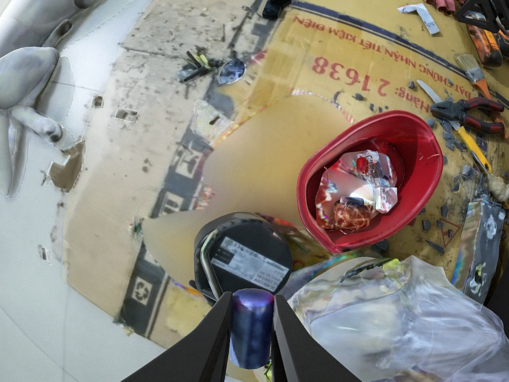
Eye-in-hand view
the yellow handled knife at [461, 132] sideways correction: Right by 34.1 centimeters
side offset from the jaws to the grey rectangular box: Right by 34.4 centimeters
the yellow handled knife at [461, 132] camera range: 32.9 centimeters
